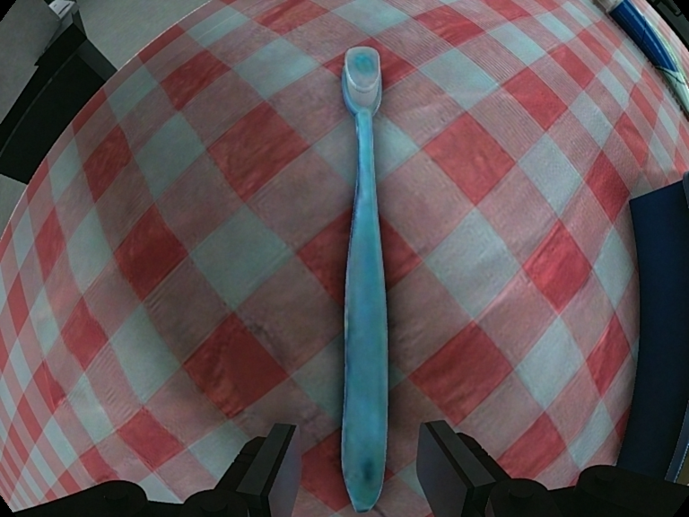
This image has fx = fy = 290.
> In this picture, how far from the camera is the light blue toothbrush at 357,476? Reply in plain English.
The camera is 82 millimeters from the light blue toothbrush at 357,476.
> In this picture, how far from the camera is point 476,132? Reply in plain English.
The camera is 103 millimeters from point 476,132.
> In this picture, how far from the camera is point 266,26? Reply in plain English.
The camera is 112 millimeters from point 266,26.
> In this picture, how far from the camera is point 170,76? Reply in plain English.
The camera is 109 millimeters from point 170,76.
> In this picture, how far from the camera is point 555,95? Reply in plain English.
The camera is 107 millimeters from point 555,95.
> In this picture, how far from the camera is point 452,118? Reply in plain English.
The camera is 104 millimeters from point 452,118.
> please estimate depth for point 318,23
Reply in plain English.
It's 111 millimeters away.
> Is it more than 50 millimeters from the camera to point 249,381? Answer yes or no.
Yes
